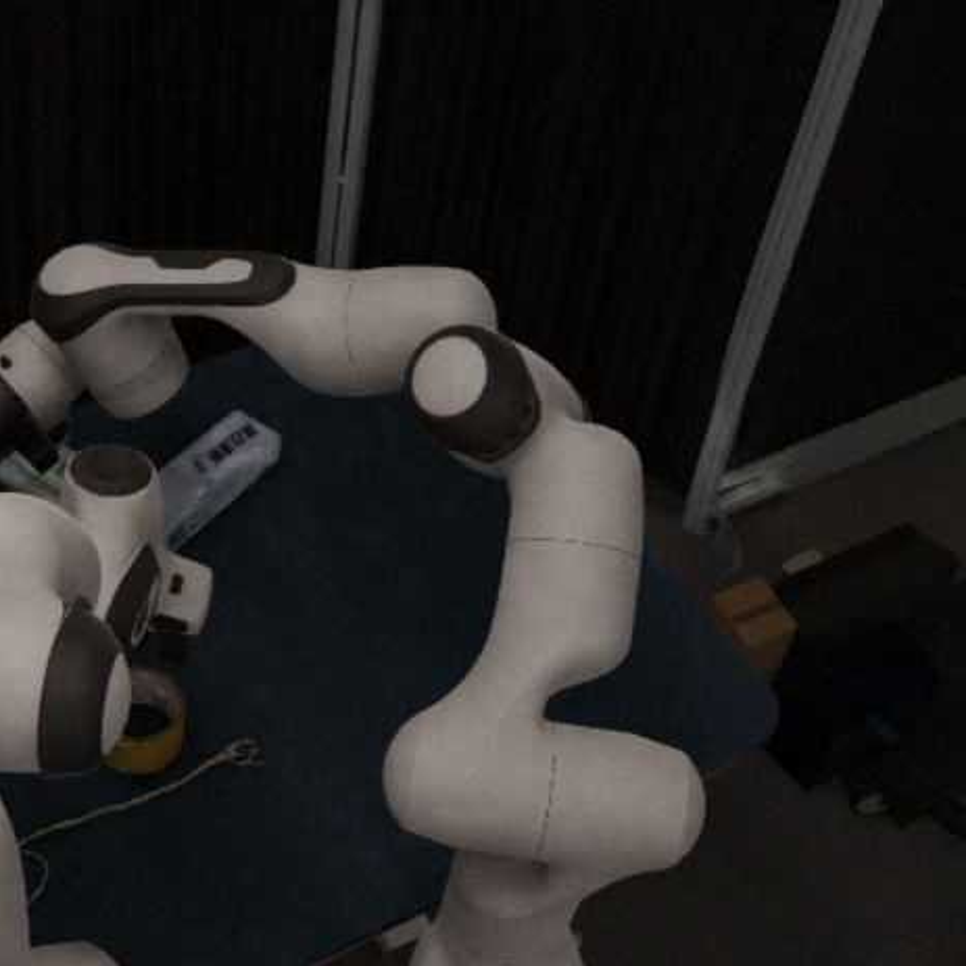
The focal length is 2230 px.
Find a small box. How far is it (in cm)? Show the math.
Position in the image: (188, 487)
Endpoints: (185, 450), (230, 502)
Apparent size = sqrt((230 - 185)**2 + (502 - 450)**2) = 69 px
Actual size ~ 7.4 cm
Distance from the camera = focal length * actual size / apparent size = 2230 * 7.4 / 69 = 239.2 cm
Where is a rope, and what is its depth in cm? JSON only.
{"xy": [224, 754], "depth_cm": 218.5}
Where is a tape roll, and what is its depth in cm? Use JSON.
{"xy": [138, 758], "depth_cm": 214.7}
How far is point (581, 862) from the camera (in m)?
1.765
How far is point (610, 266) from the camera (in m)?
3.041
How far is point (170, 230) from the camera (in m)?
2.934
